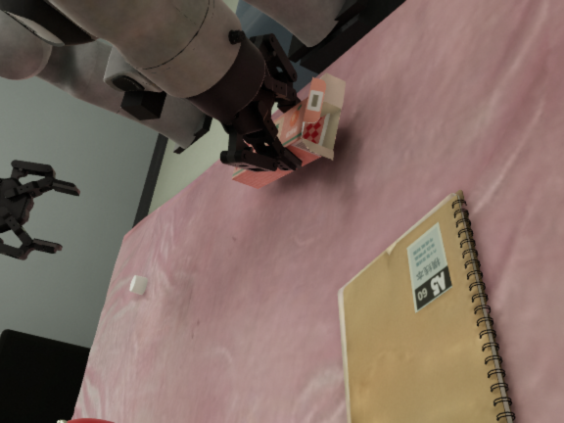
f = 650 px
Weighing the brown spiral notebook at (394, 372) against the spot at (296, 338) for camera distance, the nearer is the brown spiral notebook at (394, 372).
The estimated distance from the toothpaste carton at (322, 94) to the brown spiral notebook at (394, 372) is 26.1 cm.
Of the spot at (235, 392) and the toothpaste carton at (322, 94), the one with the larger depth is the spot at (235, 392).
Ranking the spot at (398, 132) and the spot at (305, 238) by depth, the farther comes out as the spot at (305, 238).
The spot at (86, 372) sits 141.5 cm from the camera.
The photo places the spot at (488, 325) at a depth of 39.7 cm.
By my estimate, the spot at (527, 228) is 39.5 cm from the camera.
